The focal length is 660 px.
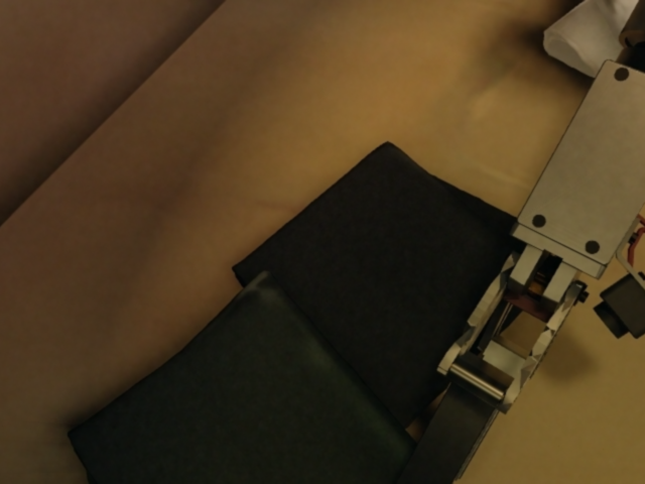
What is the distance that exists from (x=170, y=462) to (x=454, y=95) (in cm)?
34.0

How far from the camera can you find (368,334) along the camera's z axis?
38.9 centimetres

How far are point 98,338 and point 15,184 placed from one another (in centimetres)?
23.0

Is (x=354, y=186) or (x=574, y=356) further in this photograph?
(x=354, y=186)

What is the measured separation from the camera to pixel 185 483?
1.130ft

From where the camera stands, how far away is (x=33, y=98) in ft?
1.811

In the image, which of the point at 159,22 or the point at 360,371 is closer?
the point at 360,371

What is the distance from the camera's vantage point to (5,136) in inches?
21.38

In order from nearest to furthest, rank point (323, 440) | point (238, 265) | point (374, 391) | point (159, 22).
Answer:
1. point (323, 440)
2. point (374, 391)
3. point (238, 265)
4. point (159, 22)

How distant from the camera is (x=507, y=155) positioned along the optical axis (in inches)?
18.88

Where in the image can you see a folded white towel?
[564,40]

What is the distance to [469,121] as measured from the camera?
0.500 meters

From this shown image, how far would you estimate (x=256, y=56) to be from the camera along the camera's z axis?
1.823ft

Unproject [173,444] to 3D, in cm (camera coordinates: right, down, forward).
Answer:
(-8.1, 11.0, 35.6)

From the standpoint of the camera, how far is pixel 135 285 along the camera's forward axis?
43.8cm

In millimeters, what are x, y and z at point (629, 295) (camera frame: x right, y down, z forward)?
(132, 23, 287)

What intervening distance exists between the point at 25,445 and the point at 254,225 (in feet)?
0.649

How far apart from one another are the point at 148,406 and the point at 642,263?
1.040 feet
